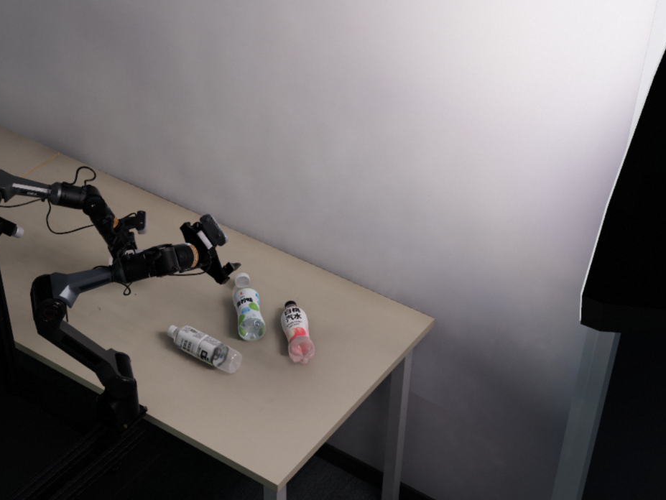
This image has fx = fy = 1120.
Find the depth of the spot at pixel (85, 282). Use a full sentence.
In this image, the depth of the spot at pixel (85, 282) is roughly 7.6 feet.
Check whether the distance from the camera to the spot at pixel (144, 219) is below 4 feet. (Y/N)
N.
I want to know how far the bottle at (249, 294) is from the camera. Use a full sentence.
The bottle at (249, 294) has a depth from the camera of 9.5 feet.
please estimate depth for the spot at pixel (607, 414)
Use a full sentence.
In this image, the depth of the spot at pixel (607, 414) is roughly 12.3 feet.
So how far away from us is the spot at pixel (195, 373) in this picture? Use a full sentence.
Seen from the camera, the spot at pixel (195, 373) lies at a depth of 9.0 feet.
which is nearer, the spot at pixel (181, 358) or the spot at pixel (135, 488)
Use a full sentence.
Of the spot at pixel (181, 358) and the spot at pixel (135, 488), the camera is closer to the spot at pixel (181, 358).
